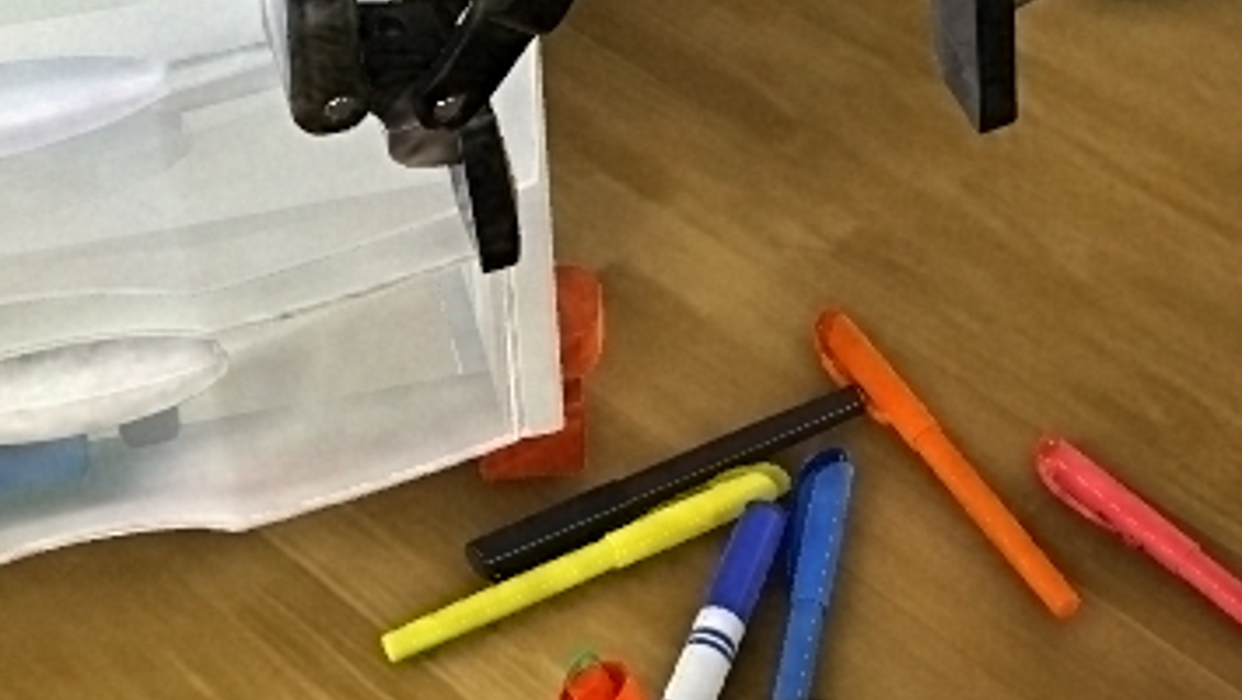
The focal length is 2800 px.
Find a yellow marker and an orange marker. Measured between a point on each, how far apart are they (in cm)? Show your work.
Yellow marker: pixel (439, 621), depth ≈ 82.2 cm
Orange marker: pixel (1016, 547), depth ≈ 83.0 cm
Offset in the image plane ≈ 17.2 cm
Depth offset = 83.0 - 82.2 = 0.8 cm
Total distance = sqrt(offset in the image plane^2 + depth offset^2) = sqrt(17.2^2 + 0.8^2) = 17.2 cm
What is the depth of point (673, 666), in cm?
81.7
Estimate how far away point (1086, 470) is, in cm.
84.7
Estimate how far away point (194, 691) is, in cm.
82.1
